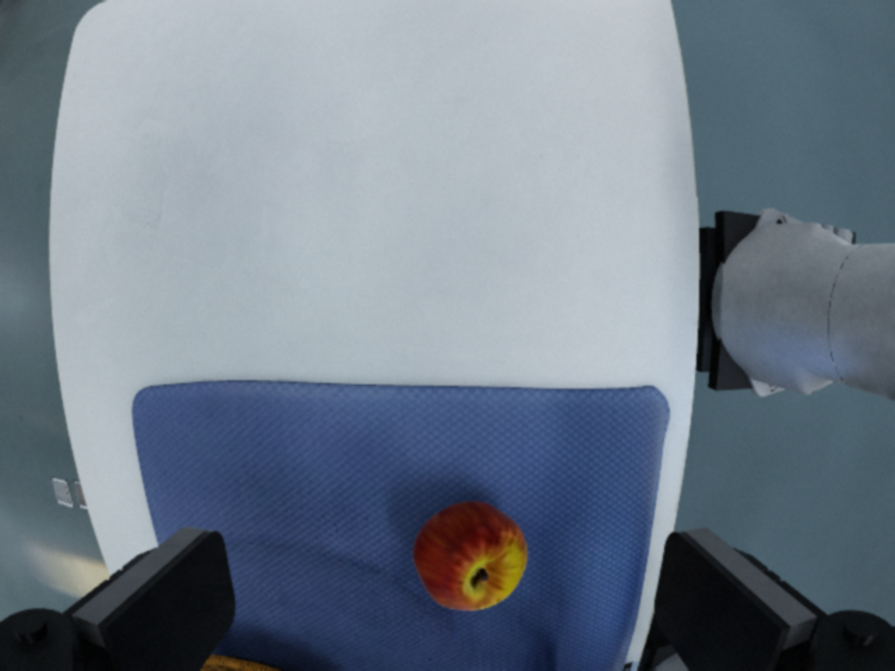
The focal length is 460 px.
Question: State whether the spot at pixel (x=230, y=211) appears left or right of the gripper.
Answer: Left.

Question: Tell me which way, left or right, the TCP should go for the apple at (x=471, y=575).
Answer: Right.

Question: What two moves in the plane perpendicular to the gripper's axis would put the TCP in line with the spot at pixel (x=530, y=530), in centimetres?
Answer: 6.5 centimetres right, 11.1 centimetres down.

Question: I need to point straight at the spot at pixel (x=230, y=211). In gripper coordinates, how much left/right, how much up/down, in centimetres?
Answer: 15.7 centimetres left, 13.0 centimetres up.

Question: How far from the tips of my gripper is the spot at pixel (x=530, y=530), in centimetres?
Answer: 27.7 centimetres.

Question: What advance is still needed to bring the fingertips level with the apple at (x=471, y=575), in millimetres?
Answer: 174 millimetres.

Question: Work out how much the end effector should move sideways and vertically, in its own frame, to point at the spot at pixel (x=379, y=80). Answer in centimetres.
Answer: 4.8 centimetres left, 22.1 centimetres up.

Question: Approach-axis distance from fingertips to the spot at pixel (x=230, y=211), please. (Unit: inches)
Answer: 8.8 inches.

